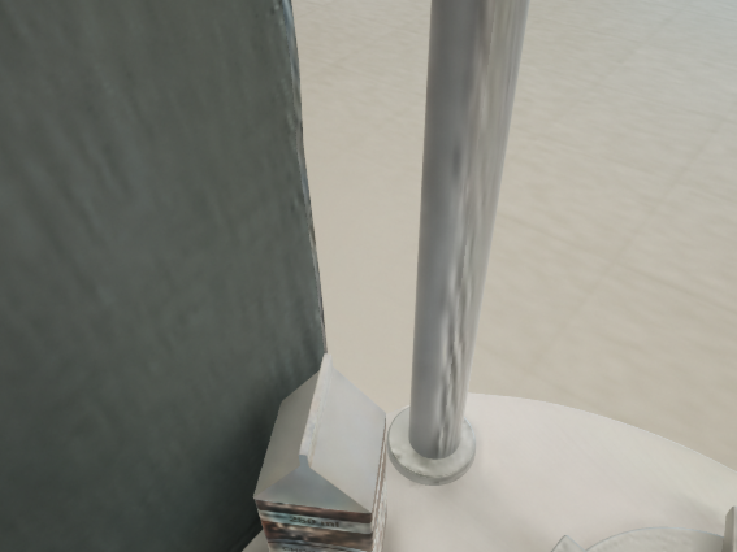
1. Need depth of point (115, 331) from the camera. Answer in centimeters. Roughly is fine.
16
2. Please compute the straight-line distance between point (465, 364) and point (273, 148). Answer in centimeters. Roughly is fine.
11
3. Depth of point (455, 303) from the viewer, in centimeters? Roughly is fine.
22
